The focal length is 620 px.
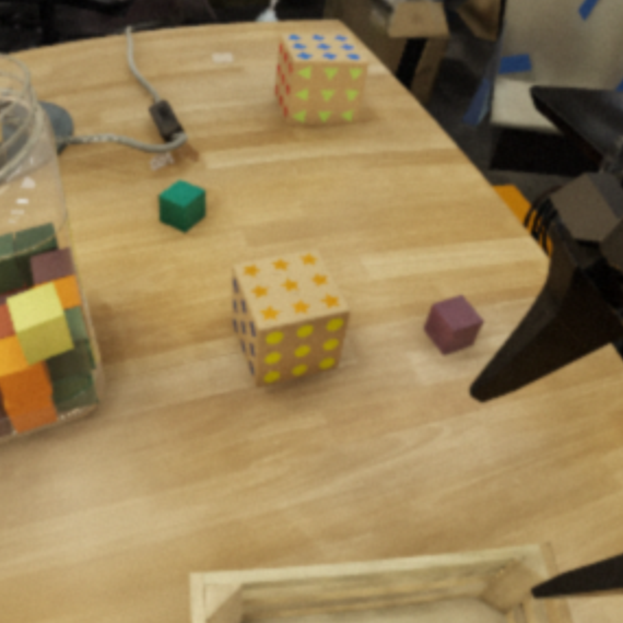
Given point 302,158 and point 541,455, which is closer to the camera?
point 541,455

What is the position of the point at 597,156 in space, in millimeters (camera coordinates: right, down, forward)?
(291, -171, 591)

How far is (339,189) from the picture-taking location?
51.6 centimetres

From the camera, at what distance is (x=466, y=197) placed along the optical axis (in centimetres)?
53.1

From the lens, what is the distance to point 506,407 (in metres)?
0.377

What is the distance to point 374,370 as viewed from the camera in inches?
15.20

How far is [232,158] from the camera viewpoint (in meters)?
0.533

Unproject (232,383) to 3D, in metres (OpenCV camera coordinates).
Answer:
(-0.047, 0.042, 0.368)

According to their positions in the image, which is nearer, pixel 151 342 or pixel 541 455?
pixel 541 455

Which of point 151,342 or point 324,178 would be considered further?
point 324,178

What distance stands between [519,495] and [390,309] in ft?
0.506

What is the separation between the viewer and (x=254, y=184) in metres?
0.508

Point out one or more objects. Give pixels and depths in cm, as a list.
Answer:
- small purple cube [453,331]: 38.2 cm
- medium cube [300,324]: 33.7 cm

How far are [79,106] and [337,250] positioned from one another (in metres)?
0.328

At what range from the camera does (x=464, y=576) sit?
26.0cm

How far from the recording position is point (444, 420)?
36.5cm

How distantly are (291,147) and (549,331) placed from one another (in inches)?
14.64

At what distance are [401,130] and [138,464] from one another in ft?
1.381
